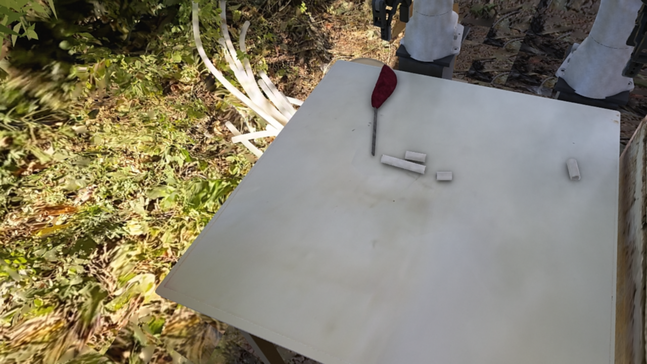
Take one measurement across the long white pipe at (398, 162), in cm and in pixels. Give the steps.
Physical size ≈ 11.1 cm
Endpoints: (381, 158), (425, 170)
Apparent size = √((425 - 381)² + (170 - 158)²) = 46 px
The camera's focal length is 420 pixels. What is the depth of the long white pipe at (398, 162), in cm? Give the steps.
Depth = focal length · physical size / apparent size = 420 · 11.1 / 46 = 101.3 cm
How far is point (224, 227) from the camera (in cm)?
98.2
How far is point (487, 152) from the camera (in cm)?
103.5
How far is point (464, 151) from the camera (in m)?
1.046
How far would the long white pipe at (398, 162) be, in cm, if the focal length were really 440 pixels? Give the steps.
Depth = focal length · physical size / apparent size = 440 · 11.1 / 46 = 106.2 cm
